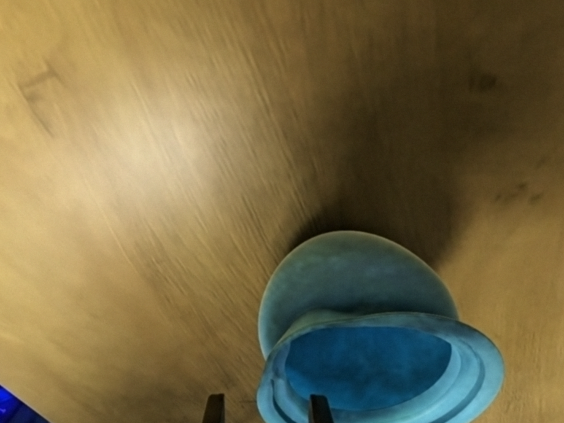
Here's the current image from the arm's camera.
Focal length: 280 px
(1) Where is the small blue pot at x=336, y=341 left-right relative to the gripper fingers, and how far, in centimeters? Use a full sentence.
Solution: Taken left-right from the claw, the small blue pot at x=336, y=341 is located 4.8 cm to the right.
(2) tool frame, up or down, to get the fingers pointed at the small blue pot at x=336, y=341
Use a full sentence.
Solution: In the gripper's own frame, the vertical direction toward the small blue pot at x=336, y=341 is down.
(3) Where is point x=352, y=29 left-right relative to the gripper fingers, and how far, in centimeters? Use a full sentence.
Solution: Taken left-right from the claw, point x=352, y=29 is located 3.9 cm to the right.
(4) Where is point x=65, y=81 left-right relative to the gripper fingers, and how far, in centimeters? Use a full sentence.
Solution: Taken left-right from the claw, point x=65, y=81 is located 9.7 cm to the left.
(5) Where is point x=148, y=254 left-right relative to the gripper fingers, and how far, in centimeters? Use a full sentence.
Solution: Taken left-right from the claw, point x=148, y=254 is located 7.6 cm to the left.
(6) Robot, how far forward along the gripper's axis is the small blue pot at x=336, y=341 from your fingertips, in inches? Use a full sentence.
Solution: Counting only the direction the gripper points, the small blue pot at x=336, y=341 is ahead of the jaw tips by 2.9 in.
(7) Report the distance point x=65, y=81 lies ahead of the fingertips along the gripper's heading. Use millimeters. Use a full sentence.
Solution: Looking down the gripper's axis, the fingertips are behind point x=65, y=81 by 38 mm.
